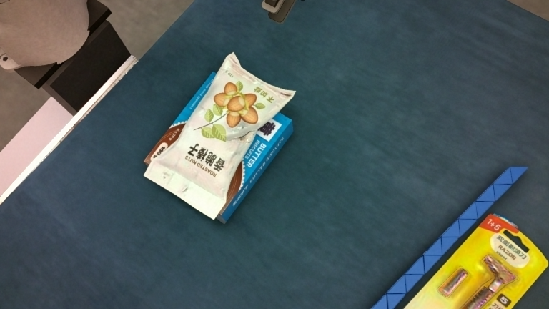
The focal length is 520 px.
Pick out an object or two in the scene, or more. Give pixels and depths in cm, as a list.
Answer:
- yellow razor package (476, 279): 66.6 cm
- blue snake puzzle (438, 251): 66.0 cm

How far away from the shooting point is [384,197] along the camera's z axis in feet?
2.34

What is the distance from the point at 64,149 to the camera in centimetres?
77.7

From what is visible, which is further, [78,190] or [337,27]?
[337,27]

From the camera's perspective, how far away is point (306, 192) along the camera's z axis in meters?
0.72

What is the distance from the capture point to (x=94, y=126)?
2.579 feet

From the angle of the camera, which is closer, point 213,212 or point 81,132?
point 213,212

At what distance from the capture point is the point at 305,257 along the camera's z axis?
69.5cm

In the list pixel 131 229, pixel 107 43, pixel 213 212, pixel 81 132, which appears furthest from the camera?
pixel 107 43

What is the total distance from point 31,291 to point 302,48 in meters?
0.52

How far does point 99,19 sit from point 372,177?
0.50 m

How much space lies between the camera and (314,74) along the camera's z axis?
2.580ft

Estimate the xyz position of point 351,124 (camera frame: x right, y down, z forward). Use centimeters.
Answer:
(11.1, -4.3, 75.4)

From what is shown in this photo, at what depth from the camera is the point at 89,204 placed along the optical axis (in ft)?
2.44

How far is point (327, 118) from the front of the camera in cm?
76.0

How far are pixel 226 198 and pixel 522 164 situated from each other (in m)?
0.41

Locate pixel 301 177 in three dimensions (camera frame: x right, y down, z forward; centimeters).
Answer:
(3.8, 3.2, 73.3)

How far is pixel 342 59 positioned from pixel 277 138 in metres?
0.18
